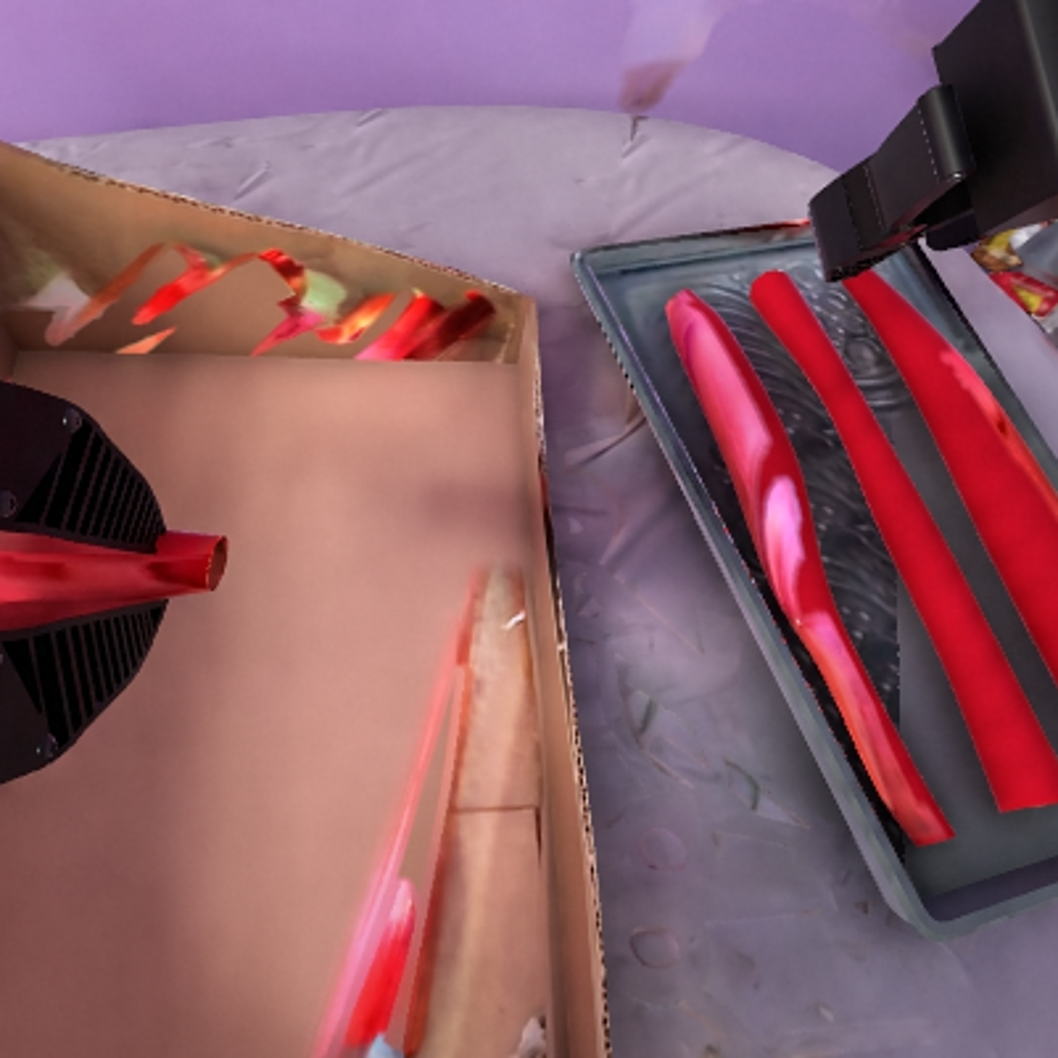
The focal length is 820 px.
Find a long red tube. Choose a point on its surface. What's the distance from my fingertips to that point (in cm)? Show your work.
Where the fingertips would meet: pixel (108, 577), depth ≈ 17.6 cm
Long red tube: pixel (1022, 745), depth ≈ 30.8 cm
Forward = object depth - fingertip depth = 30.8 - 17.6 = 13.2 cm
Right of the fingertips ≈ 28.7 cm
Down from the fingertips ≈ 8.0 cm
Straight-line distance = √(forward² + right² + down²) = √(13.2² + 28.7² + 8.0²) = 32.6 cm
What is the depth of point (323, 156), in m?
0.450
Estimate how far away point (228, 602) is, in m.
0.332
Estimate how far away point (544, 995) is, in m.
0.283
